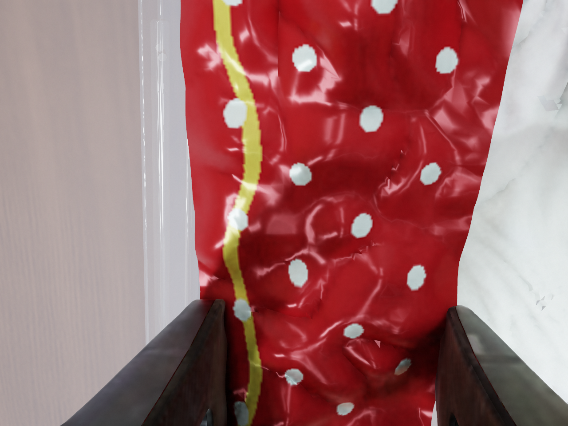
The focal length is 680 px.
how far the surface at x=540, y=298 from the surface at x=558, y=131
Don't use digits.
thirty-three millimetres
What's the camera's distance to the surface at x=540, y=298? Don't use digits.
one hundred thirty-five millimetres
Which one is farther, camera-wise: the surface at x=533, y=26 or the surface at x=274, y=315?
the surface at x=533, y=26
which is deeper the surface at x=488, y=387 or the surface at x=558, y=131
the surface at x=558, y=131
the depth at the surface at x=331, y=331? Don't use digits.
ninety millimetres
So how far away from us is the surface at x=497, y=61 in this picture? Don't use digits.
eighty-one millimetres
